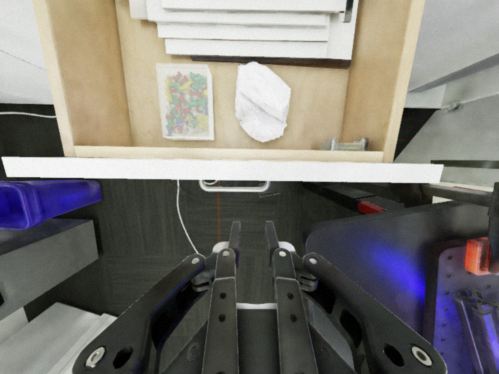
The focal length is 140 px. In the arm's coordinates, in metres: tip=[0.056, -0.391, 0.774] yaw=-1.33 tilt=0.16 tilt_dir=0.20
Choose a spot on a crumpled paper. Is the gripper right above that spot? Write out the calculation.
Crumpled paper: pixel (271, 102)
Going straight down, the gripper lands at: (249, 170)
Error right in the picture ≈ 0.025 m
Error up in the picture ≈ 0.140 m
Picture right, in the arm's axes = (cos(yaw), sin(yaw)) = (cos(-1.33), sin(-1.33)) = (0.238, -0.971)
Picture up, in the arm's axes = (-sin(yaw), cos(yaw)) = (0.971, 0.238)
Move = error right × picture right + error up × picture up = 0.025 × (0.238, -0.971) + 0.140 × (0.971, 0.238) = (0.142, 0.009) m
New position = tip + move = (0.056, -0.391) + (0.142, 0.009) = (0.198, -0.382) m
Distance to move = √(0.142² + 0.009²) = 0.142 m
Lined up (within 0.02 m)? 0.142 ≥ 0.02, so no
